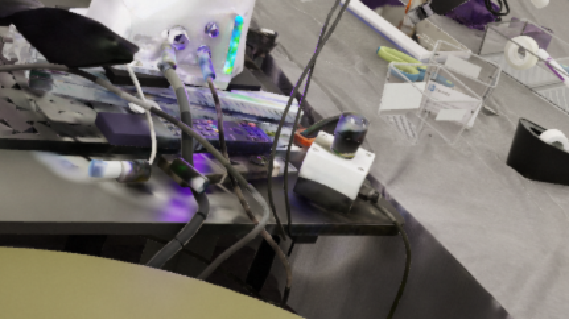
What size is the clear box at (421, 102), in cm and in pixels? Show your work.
True size ≈ 12.4 cm
Endpoints: (385, 80), (464, 128)
Size in pixels = √((464 − 385)² + (128 − 80)²) = 92 px
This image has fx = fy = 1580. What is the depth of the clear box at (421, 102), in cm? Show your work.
Depth = focal length × true size ÷ size in pixels = 1580 × 12.4 ÷ 92 = 213.0 cm
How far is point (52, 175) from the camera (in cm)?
167.7
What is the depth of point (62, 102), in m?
1.80
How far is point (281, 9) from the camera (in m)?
2.36
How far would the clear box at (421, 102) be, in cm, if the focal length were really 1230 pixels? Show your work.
Depth = focal length × true size ÷ size in pixels = 1230 × 12.4 ÷ 92 = 165.8 cm
